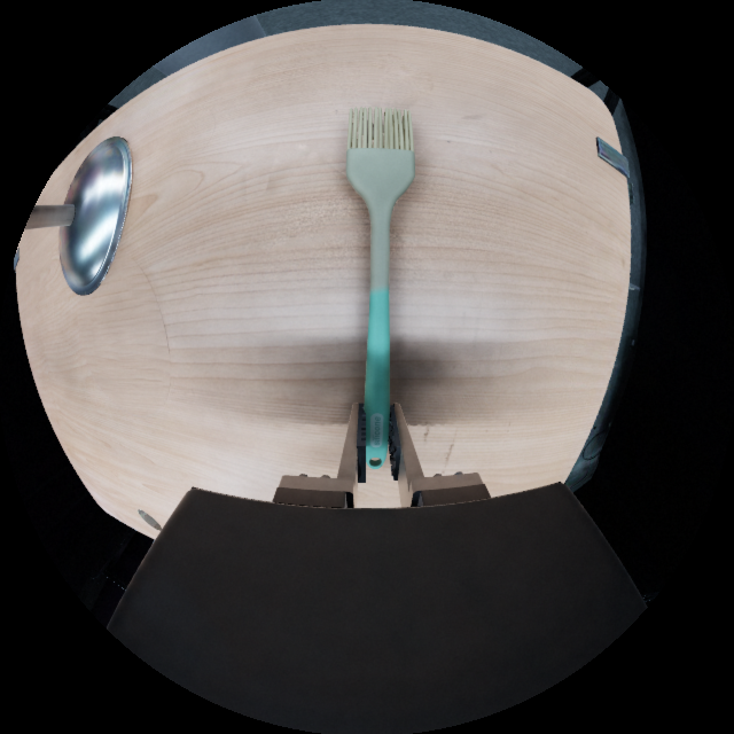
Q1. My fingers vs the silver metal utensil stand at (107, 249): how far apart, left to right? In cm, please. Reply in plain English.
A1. Measured left/right from the fingertips, the silver metal utensil stand at (107, 249) sits 20.5 cm left.

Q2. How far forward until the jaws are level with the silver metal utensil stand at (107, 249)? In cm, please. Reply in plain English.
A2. Depth-wise, along the approach, the silver metal utensil stand at (107, 249) lies in front of the fingers by 0.7 cm.

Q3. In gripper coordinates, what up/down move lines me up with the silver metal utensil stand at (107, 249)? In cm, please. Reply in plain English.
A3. For the arm to point straight at the silver metal utensil stand at (107, 249), its up/down shift in the end effector's frame is 12.8 cm up.

